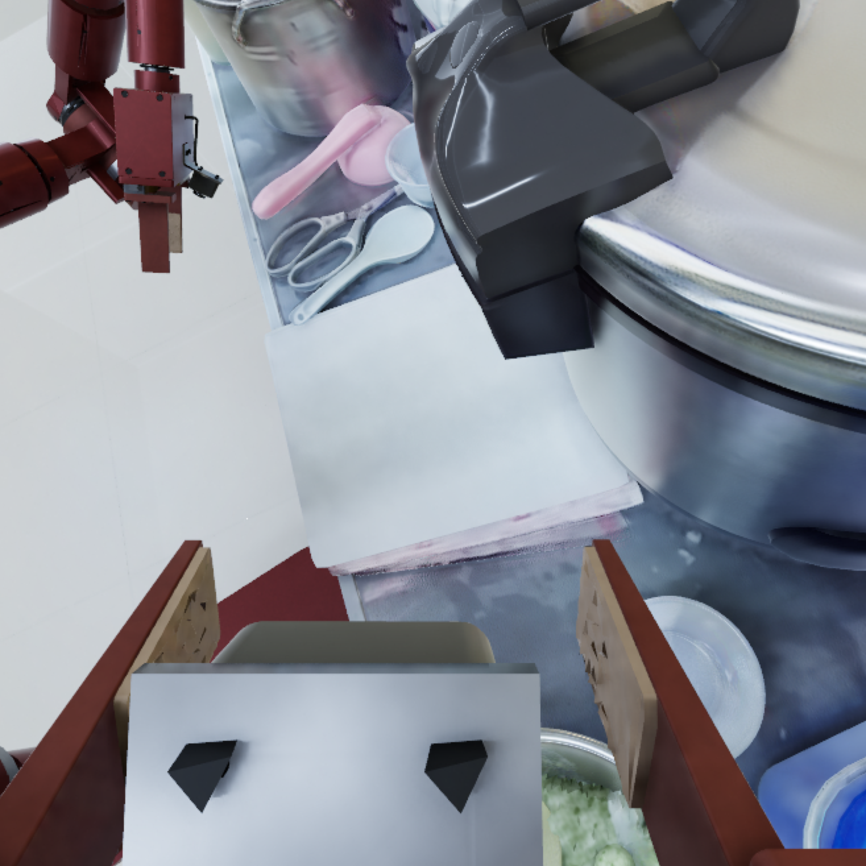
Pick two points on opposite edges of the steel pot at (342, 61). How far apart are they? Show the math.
Actual size ≈ 20.6 cm
Edges: (239, 79), (405, 0)
Size in pixels = √((405 - 239)² + (79 - 0)²) = 184 px
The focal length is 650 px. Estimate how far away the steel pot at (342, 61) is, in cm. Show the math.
Depth = focal length · actual size / size in pixels = 650 · 20.6 / 184 = 72.8 cm
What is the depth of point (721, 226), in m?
0.230
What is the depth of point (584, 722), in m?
0.472
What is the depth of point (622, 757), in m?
0.105
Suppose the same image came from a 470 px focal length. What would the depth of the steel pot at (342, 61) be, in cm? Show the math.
Depth = focal length · actual size / size in pixels = 470 · 20.6 / 184 = 52.6 cm
